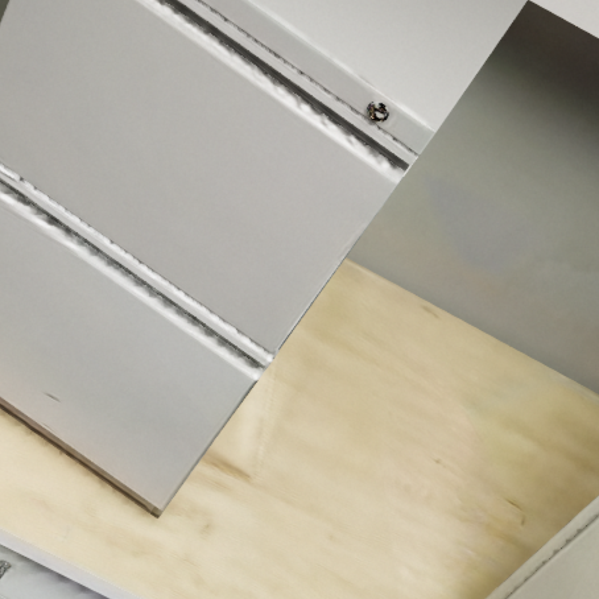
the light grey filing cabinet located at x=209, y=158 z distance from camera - 1.48 metres
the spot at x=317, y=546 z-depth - 1.92 metres
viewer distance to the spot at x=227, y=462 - 1.94 metres
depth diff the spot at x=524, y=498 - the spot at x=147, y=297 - 0.49 metres
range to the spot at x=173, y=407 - 1.69 metres
